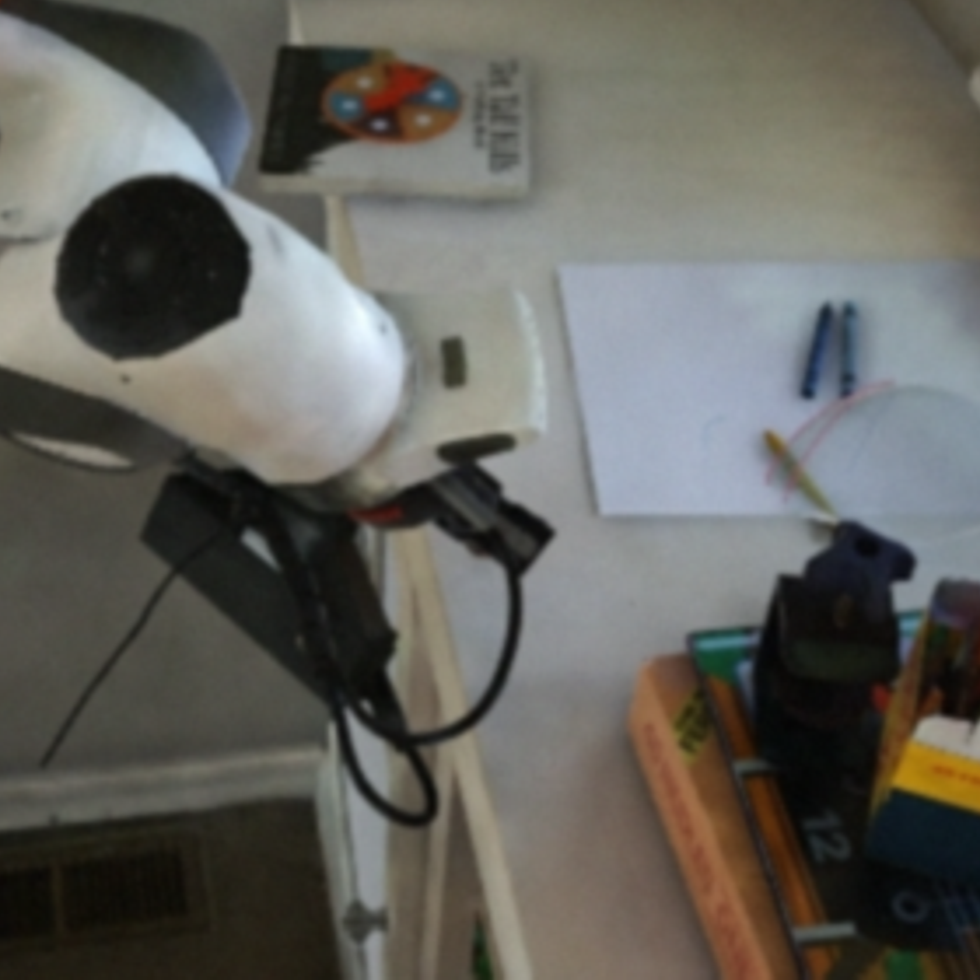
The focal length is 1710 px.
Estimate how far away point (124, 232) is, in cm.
59.9
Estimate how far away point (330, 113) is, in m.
1.19
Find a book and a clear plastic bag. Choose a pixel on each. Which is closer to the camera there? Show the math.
Book: at (295, 103), depth: about 120.6 cm
Clear plastic bag: at (869, 463), depth: about 88.4 cm
Depths: 88.4 < 120.6
Closer to the camera: clear plastic bag
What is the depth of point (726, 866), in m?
0.72
